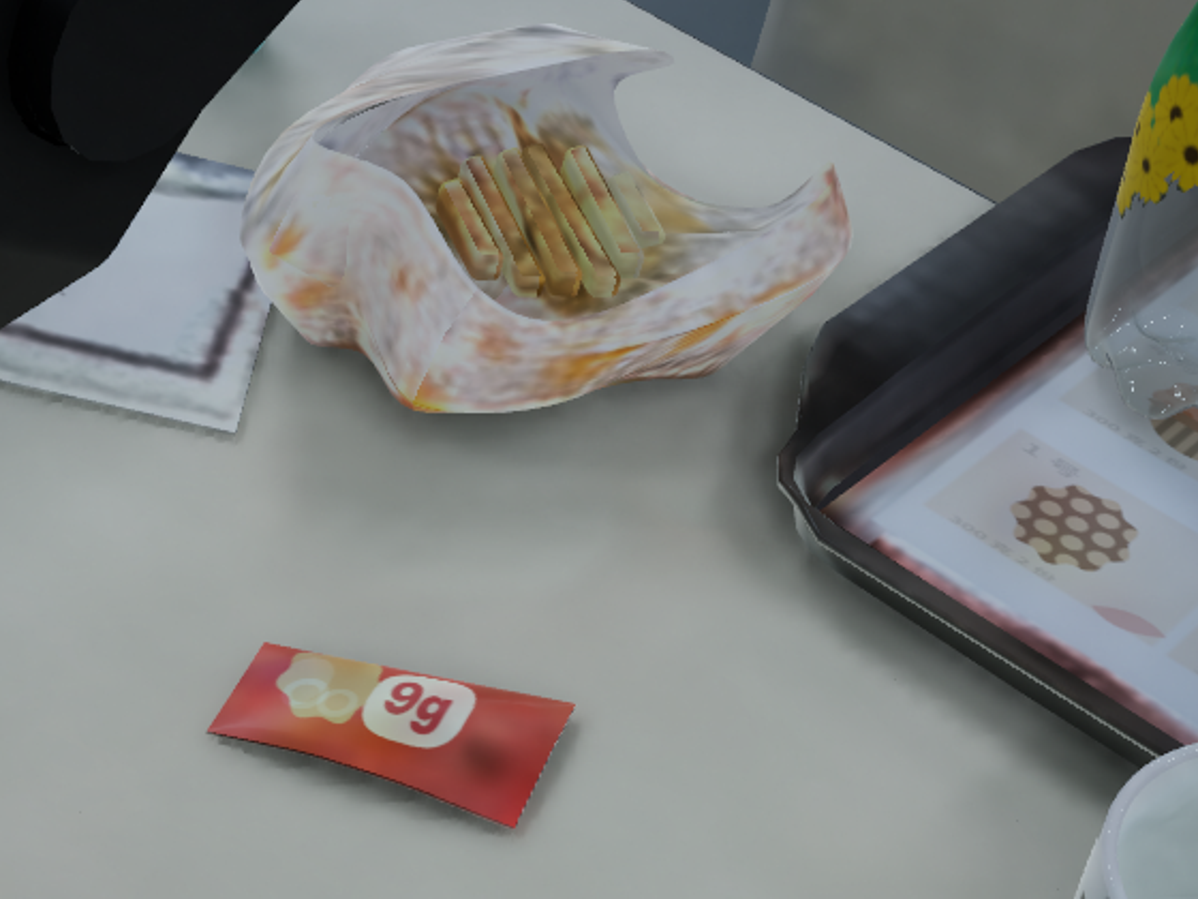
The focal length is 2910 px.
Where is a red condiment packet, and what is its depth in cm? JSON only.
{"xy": [426, 722], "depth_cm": 73.8}
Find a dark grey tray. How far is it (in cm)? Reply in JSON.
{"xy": [899, 386], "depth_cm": 85.3}
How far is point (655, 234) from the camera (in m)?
0.866
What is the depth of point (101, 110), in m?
0.379
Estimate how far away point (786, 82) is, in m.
1.304
